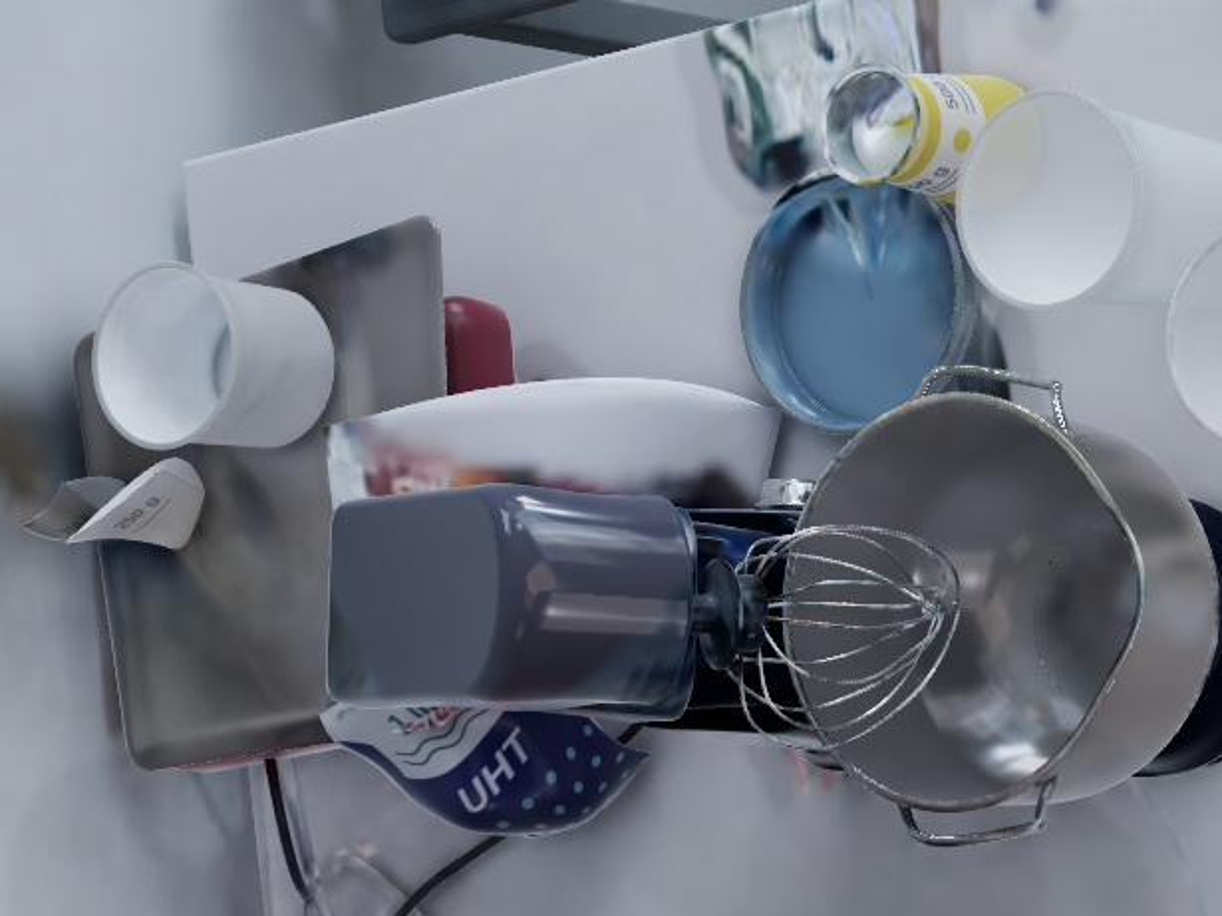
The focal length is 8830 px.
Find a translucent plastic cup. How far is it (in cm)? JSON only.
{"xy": [167, 392], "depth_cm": 483.3}
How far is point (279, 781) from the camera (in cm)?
489.4
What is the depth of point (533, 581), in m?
4.318
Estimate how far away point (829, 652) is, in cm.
453.8
